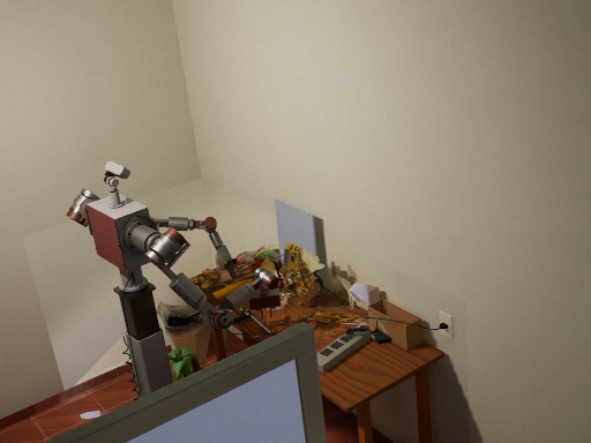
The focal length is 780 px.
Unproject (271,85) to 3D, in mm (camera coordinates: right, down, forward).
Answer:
(-120, -687, 3944)

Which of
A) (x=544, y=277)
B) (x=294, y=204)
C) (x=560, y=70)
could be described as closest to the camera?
(x=560, y=70)

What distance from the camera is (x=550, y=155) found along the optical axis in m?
2.634

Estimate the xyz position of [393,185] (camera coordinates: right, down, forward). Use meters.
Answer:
(0.425, -0.158, 3.389)

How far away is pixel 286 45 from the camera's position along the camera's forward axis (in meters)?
3.719

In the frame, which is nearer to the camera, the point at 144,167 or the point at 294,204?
the point at 294,204

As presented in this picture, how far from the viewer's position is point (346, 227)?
3792mm

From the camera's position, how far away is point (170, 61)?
4.643 metres

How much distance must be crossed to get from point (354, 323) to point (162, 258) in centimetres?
103.9

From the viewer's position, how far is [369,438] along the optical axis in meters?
3.381

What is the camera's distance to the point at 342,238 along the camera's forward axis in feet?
12.649

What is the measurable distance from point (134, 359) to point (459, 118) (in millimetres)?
1961

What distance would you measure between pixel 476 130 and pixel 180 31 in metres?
2.305

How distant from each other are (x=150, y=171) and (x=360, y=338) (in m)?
1.895

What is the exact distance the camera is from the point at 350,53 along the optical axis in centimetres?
334.3

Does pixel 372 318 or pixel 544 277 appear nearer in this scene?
pixel 544 277

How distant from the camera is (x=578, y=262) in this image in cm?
267.9
